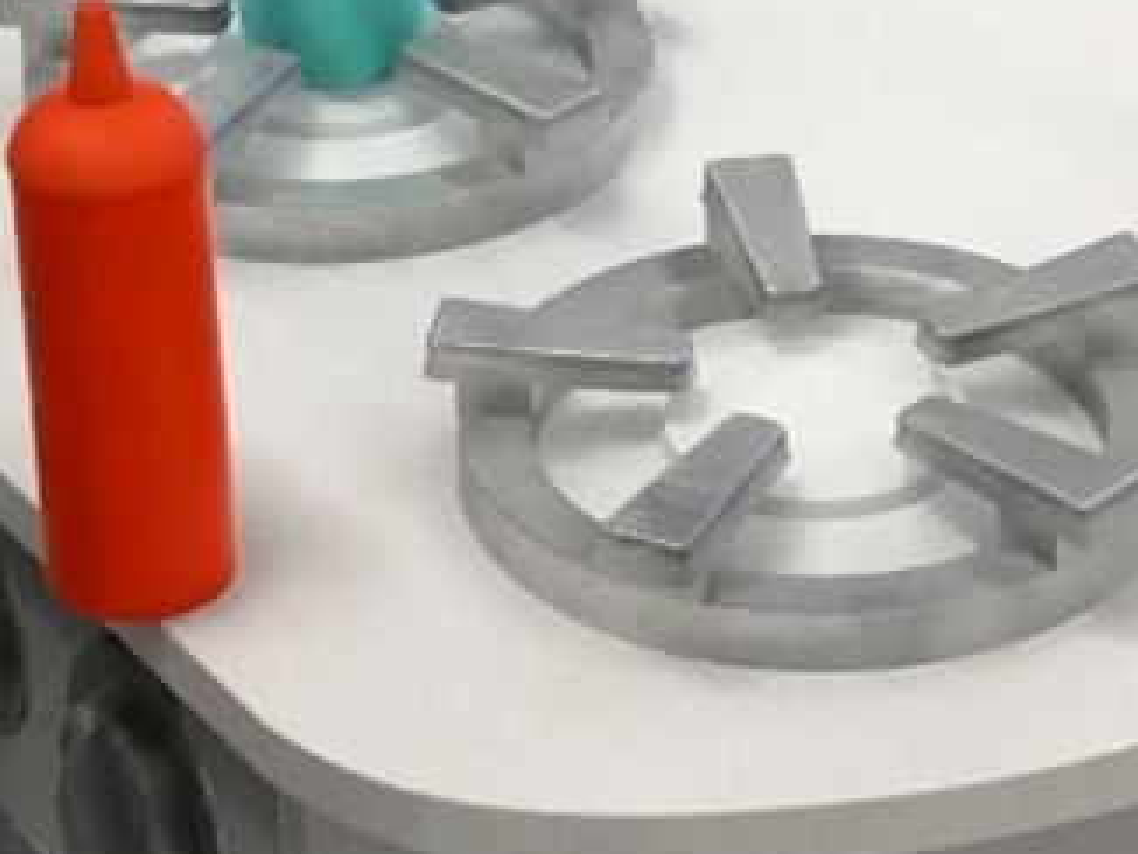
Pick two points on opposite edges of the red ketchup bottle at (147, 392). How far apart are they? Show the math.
Real size ≈ 3.4 cm
Endpoints: (31, 403), (223, 386)
Size in pixels = √((223 - 31)² + (403 - 386)²) = 193 px
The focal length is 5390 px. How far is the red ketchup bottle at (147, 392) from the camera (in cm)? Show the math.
Distance = focal length · real size / size in pixels = 5390 · 3.4 / 193 = 95.0 cm
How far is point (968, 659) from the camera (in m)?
0.927
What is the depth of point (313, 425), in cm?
100.7
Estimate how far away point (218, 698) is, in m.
0.936
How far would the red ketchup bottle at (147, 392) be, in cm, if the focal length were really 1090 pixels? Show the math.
Distance = focal length · real size / size in pixels = 1090 · 3.4 / 193 = 19.2 cm
